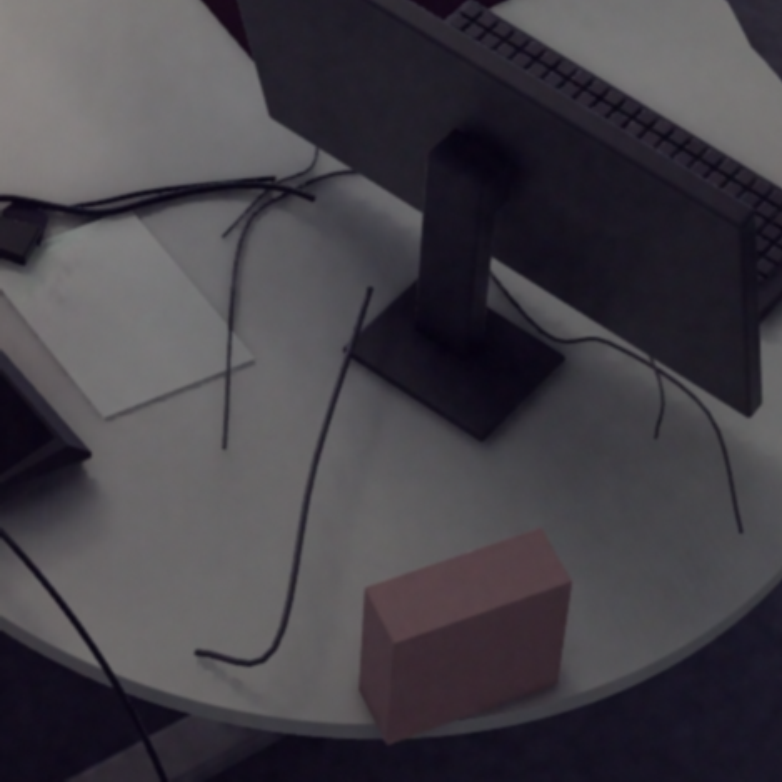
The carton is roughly 19 cm across.
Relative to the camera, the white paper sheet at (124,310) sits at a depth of 307 cm.
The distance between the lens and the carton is 274 cm.
